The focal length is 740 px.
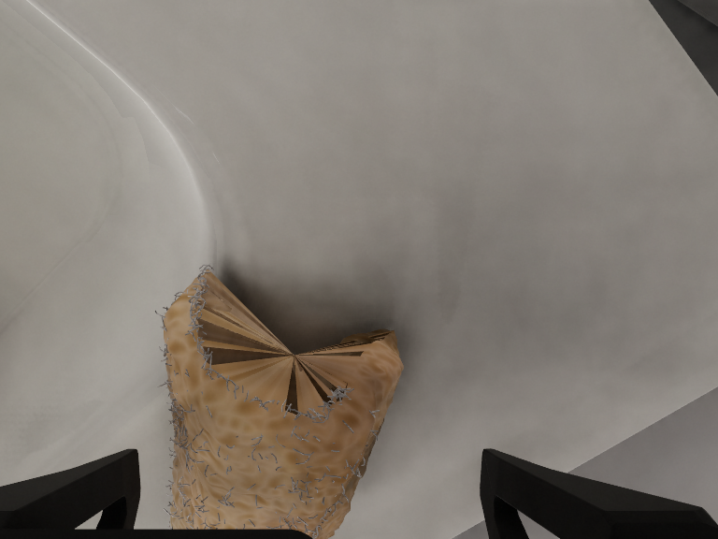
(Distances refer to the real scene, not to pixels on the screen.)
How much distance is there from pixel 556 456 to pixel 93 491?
0.150m

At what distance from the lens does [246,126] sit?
0.583 feet

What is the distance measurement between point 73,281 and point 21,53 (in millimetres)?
98

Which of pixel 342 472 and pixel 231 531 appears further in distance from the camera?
pixel 342 472

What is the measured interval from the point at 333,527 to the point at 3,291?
0.661ft

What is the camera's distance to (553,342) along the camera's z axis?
0.225m

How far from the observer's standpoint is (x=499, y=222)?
19.9cm

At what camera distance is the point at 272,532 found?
11.8 centimetres

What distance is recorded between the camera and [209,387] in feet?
0.599

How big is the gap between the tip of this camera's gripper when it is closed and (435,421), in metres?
0.057

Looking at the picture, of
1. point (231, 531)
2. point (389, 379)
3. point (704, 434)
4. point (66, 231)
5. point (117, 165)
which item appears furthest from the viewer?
point (66, 231)

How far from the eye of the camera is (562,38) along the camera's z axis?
0.563ft

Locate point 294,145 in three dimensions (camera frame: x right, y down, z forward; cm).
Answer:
(-1.6, -3.1, 18.2)

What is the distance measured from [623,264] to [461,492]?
3.86 inches

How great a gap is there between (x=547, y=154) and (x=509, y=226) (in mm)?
22

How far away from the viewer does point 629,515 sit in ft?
0.414

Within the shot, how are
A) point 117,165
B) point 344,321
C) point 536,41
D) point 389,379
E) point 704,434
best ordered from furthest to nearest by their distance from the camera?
point 117,165, point 704,434, point 344,321, point 389,379, point 536,41

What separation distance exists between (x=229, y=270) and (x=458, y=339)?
71 millimetres

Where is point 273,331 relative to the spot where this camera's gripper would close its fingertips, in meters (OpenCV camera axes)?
(-0.012, -0.036, 0.016)

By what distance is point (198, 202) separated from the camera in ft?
0.719

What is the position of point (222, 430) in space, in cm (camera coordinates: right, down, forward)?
(-3.3, 3.9, 17.9)

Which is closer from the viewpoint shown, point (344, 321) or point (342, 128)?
point (342, 128)

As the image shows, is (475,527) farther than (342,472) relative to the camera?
Yes

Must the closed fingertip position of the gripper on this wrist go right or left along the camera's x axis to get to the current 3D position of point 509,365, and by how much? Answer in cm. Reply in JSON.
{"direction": "right", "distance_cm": 5.9}

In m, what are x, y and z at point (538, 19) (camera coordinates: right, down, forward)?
(0.040, -0.056, 0.169)

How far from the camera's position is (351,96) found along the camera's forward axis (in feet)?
0.576

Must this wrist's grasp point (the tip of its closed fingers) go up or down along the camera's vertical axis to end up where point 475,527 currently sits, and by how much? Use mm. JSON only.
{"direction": "down", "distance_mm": 54}
